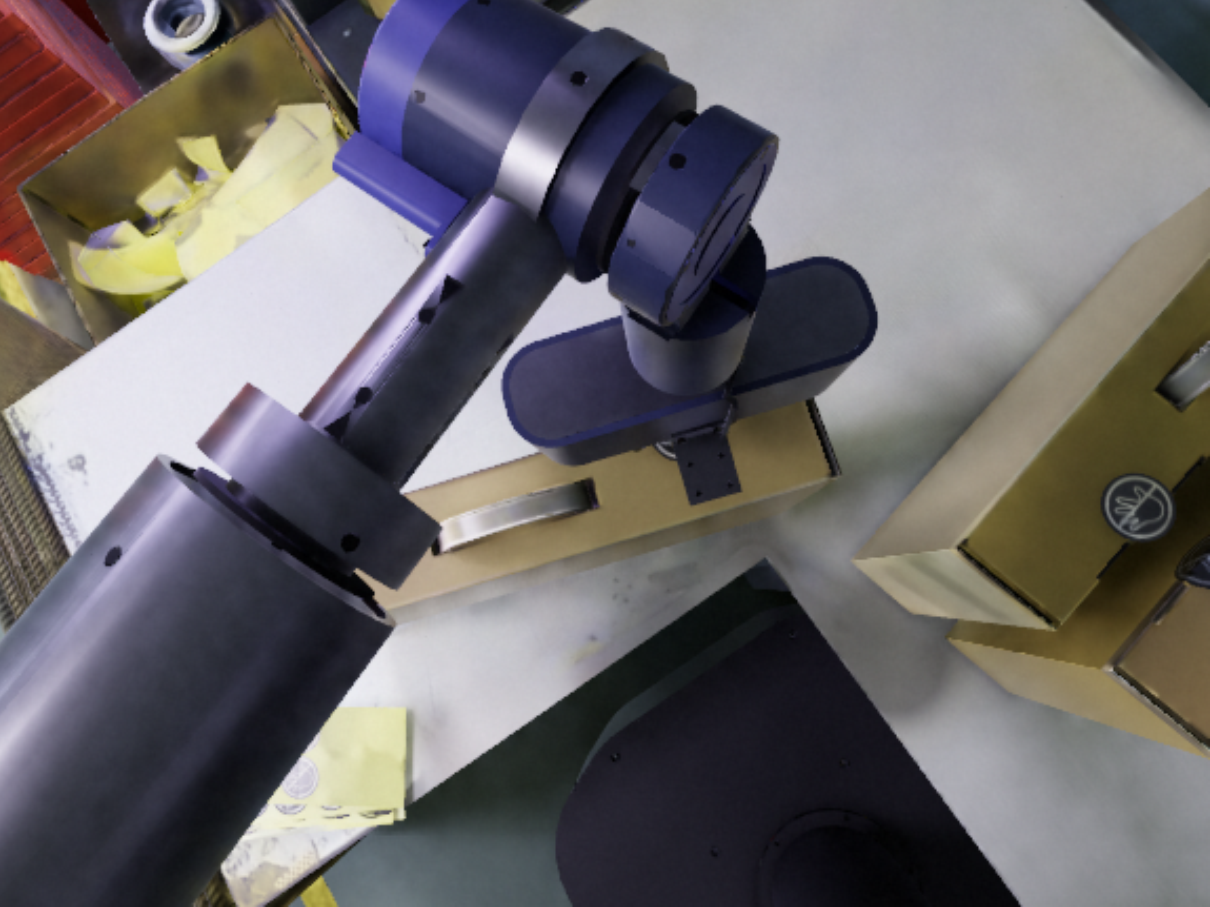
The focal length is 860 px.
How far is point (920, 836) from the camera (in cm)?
104.5
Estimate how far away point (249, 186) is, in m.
1.351
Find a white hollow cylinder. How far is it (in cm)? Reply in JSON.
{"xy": [171, 3], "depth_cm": 138.0}
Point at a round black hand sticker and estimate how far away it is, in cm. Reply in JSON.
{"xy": [1147, 510], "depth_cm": 49.9}
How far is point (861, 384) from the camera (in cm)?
84.2
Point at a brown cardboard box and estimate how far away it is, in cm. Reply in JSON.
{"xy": [1091, 384], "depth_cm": 53.5}
